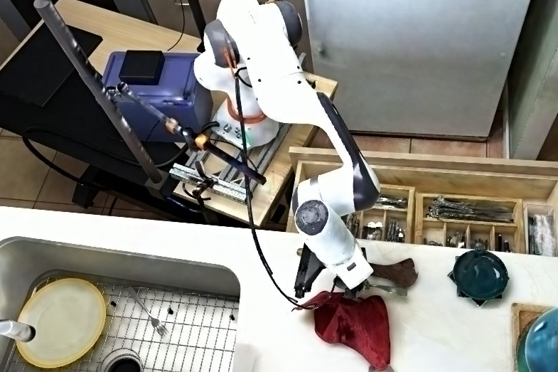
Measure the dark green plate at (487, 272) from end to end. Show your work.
Physical size ~ 13.0 cm
Edges: (452, 274), (508, 274)
Size in the image = 508 - 452 = 56 px
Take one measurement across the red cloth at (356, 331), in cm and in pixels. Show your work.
Physical size ~ 17.7 cm
Edges: (314, 331), (389, 331)
Size in the image = 389 - 314 = 75 px
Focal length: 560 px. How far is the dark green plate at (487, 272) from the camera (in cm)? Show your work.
Depth = focal length * physical size / size in the image = 560 * 13.0 / 56 = 130.0 cm
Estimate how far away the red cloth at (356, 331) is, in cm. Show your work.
Depth = focal length * physical size / size in the image = 560 * 17.7 / 75 = 132.2 cm
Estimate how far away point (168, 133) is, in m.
1.843
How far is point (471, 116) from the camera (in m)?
2.473
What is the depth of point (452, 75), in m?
2.265
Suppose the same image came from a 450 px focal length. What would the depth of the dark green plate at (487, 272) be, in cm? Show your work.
Depth = focal length * physical size / size in the image = 450 * 13.0 / 56 = 104.5 cm
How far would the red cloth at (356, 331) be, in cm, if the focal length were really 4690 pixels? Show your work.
Depth = focal length * physical size / size in the image = 4690 * 17.7 / 75 = 1106.8 cm
